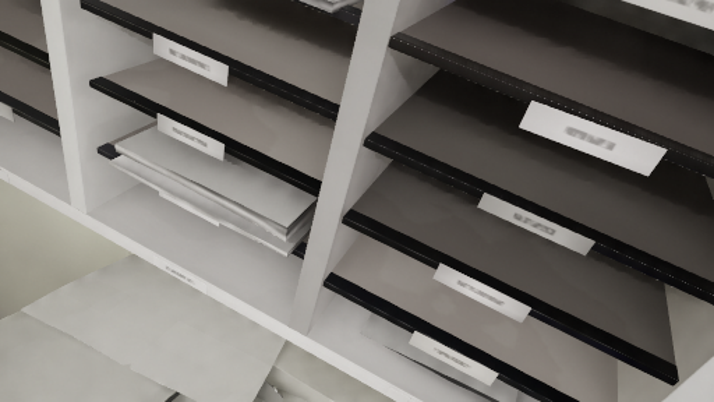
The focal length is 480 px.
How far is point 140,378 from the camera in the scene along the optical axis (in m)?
0.536

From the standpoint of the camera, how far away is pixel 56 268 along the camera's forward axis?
1207 millimetres

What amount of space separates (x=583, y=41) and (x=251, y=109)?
0.272 m

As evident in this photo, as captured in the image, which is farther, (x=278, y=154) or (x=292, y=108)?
(x=292, y=108)

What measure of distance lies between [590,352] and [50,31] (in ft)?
1.579

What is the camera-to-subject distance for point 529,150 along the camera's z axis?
34.1 centimetres

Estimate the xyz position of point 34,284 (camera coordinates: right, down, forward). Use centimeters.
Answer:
(-87.2, 22.4, 130.2)

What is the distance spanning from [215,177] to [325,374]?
0.376 meters

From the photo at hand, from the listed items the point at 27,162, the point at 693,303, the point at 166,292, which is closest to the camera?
the point at 693,303

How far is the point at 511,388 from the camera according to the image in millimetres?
405

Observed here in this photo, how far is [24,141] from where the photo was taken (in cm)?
52.2

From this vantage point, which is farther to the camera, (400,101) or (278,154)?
(278,154)

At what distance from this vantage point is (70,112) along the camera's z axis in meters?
0.397

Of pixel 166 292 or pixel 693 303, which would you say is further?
pixel 166 292

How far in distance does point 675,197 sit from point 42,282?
56.31 inches

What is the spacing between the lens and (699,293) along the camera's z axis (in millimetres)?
256

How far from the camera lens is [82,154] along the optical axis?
0.424 meters

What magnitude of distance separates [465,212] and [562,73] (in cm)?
13.1

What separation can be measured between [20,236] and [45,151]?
0.867m

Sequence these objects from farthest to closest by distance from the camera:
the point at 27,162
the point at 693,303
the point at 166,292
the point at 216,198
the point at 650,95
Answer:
the point at 166,292 → the point at 27,162 → the point at 216,198 → the point at 693,303 → the point at 650,95

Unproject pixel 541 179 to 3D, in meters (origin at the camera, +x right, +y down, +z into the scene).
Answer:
(0.119, -0.014, 0.311)

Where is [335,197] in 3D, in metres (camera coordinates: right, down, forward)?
(-0.015, -0.002, 0.324)

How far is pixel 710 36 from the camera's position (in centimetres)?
44.4
